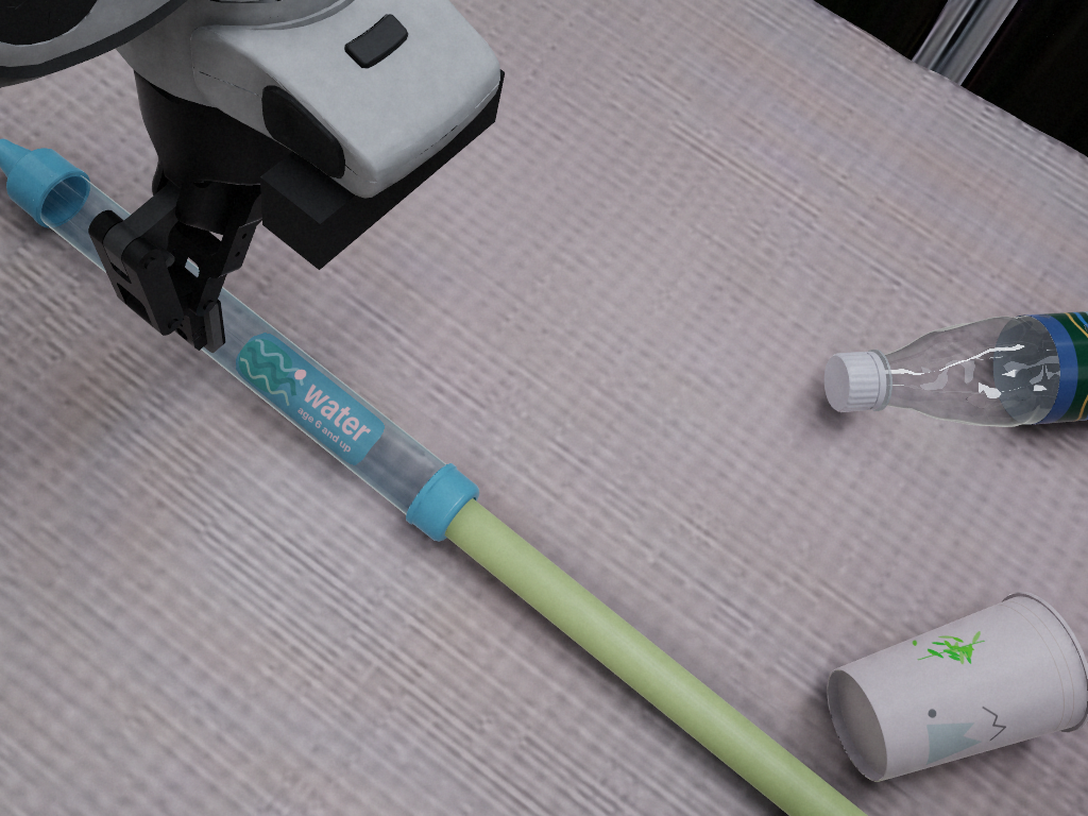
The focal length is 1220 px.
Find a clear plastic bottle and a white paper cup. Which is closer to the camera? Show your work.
Clear plastic bottle: pixel (990, 390), depth ≈ 62.6 cm
White paper cup: pixel (941, 686), depth ≈ 53.5 cm
Comparison: 53.5 < 62.6
Closer: white paper cup
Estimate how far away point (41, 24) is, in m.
0.281
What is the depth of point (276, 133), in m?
0.375
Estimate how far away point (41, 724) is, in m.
0.516
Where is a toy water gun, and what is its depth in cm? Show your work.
Pixel: (349, 415)
Edge pixels: (313, 440), (352, 389)
Size in pixels = √((352 - 313)² + (440 - 389)²) = 64 px
Real size ≈ 3.0 cm
Distance = focal length · real size / size in pixels = 1220 · 3.0 / 64 = 57.2 cm
